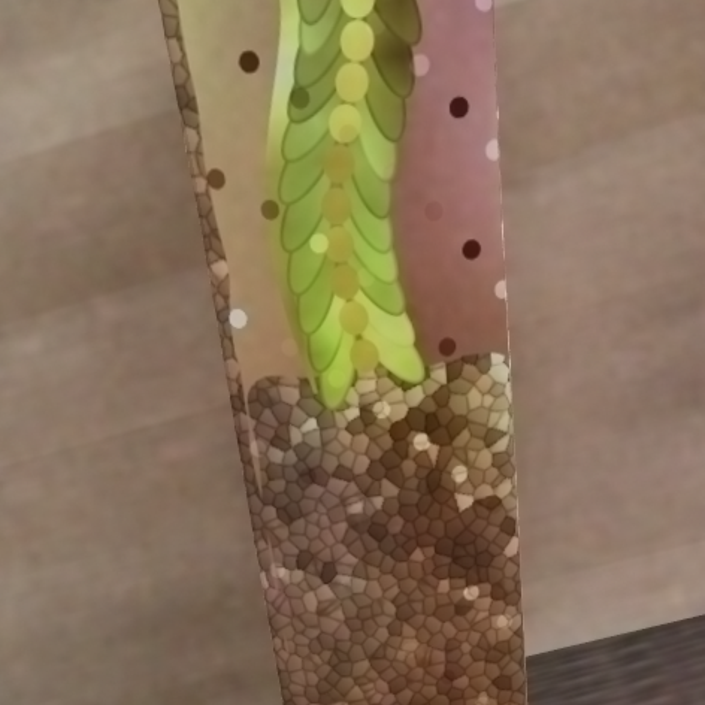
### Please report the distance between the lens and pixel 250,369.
11.4 centimetres

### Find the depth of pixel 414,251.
11.0 centimetres

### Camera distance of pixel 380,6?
10.3 centimetres

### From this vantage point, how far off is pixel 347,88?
10.5 centimetres

